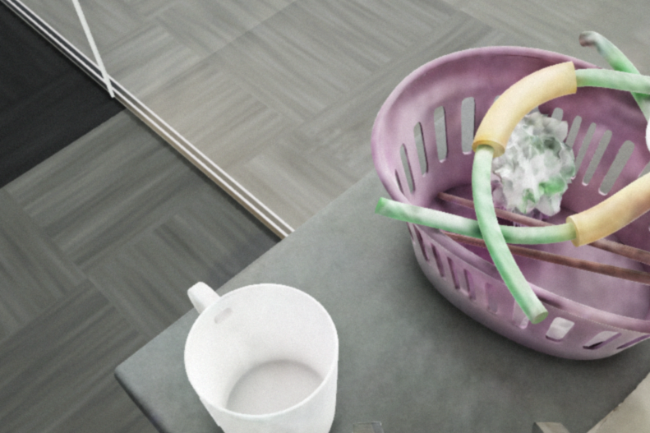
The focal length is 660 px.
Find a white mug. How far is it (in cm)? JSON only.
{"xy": [261, 403], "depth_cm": 38.7}
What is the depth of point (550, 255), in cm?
37.4
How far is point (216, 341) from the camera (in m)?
0.351
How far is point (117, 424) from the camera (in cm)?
101.1
